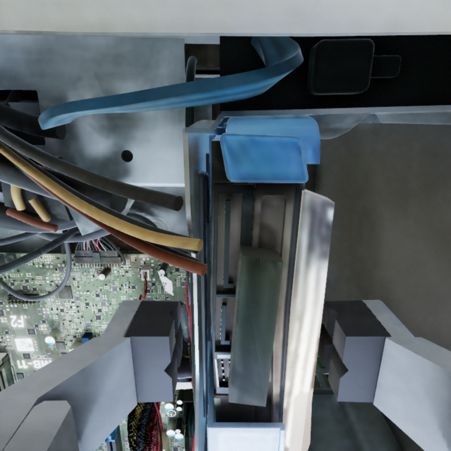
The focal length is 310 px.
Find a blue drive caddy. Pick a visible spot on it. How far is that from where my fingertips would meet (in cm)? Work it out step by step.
Where the fingertips would meet: at (249, 319), depth ~ 8.5 cm
Blue drive caddy: at (261, 168), depth ~ 5.3 cm
Ahead = object depth - fingertip depth = 5.3 - 8.5 = -3.2 cm
Right of the fingertips ~ -0.1 cm
Down from the fingertips ~ -3.6 cm
Total distance = sqrt(ahead**2 + right**2 + down**2) = sqrt((-3.2)**2 + (-0.1)**2 + (-3.6)**2) = 4.8 cm
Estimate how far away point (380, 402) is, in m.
0.068
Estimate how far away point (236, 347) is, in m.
0.068
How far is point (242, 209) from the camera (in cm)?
6.4
